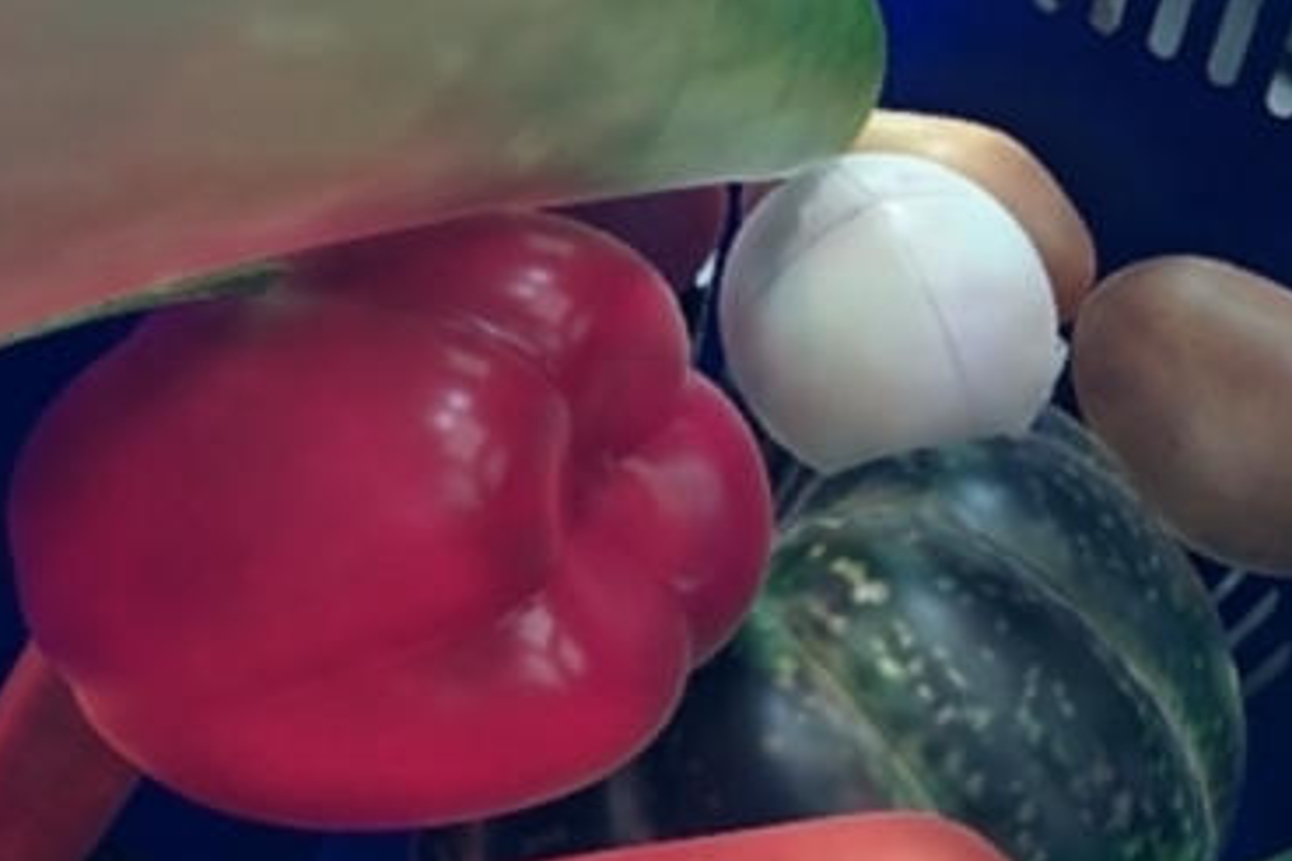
Is the brown potato at (1251,484) nearer the camera than the red pepper at (467,631), or is it the reverse? Answer in JSON.

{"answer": "red pepper"}

Would the round white vegetable make it through a 7 centimeters-wide passage? Answer in JSON.

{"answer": true}

If I'm looking through this camera, how far away is the round white vegetable? Give it in centimetres. Answer in JSON.

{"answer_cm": 12.0}

